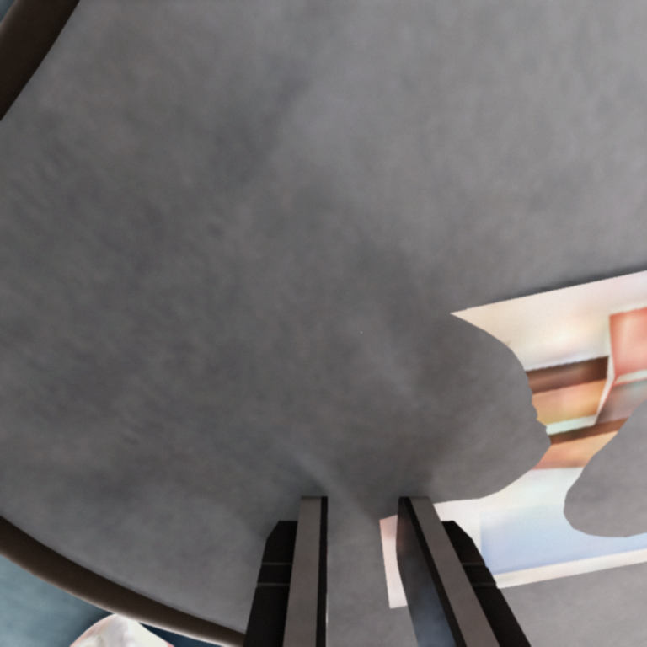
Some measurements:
[request] Range to the spot at pixel (2, 542) (metres)?
[reply] Close to 0.07 m.
[request] Would you say the spot at pixel (70, 181) or the spot at pixel (591, 560) is farther from the camera?
[reply] The spot at pixel (591, 560), by depth.
[request] Give the 3D distance separating the spot at pixel (353, 431) and the spot at pixel (641, 373). Give it in metres.
[reply] About 0.07 m apart.
[request] distance camera the picture card at (580, 399)
Give it in metres.
[reply] The depth is 0.08 m.
[request] What's the depth of the spot at pixel (538, 430) in this frame (metres)?
[reply] I'd estimate 0.08 m.
